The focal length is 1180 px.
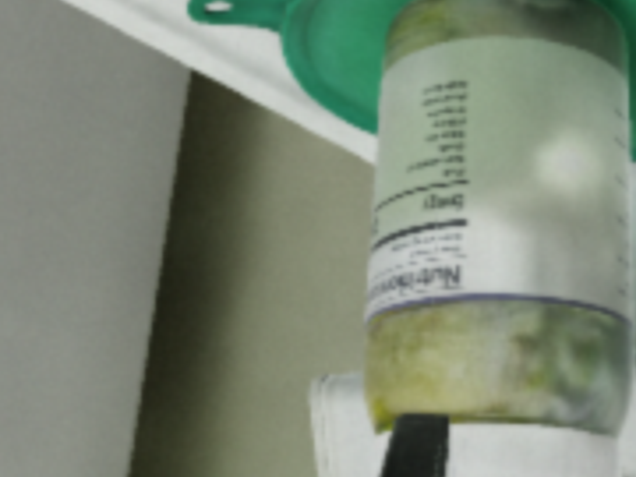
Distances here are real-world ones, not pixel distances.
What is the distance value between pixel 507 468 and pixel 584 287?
0.181 ft

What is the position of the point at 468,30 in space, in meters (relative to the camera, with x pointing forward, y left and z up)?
(0.358, -0.046, 0.064)

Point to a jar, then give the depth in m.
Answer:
[524,199], 0.336 m

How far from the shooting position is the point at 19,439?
66.9 centimetres

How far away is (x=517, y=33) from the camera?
0.35 m

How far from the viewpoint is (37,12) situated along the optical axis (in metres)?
0.71

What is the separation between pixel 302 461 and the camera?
0.74 m

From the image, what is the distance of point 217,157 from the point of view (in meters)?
0.88

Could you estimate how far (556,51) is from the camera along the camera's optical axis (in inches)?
13.88

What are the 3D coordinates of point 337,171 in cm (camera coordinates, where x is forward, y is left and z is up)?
(78.9, -1.4, 4.5)

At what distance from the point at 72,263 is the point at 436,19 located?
0.39 m

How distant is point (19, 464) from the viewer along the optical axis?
668 millimetres

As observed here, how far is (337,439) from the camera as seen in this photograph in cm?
51.1
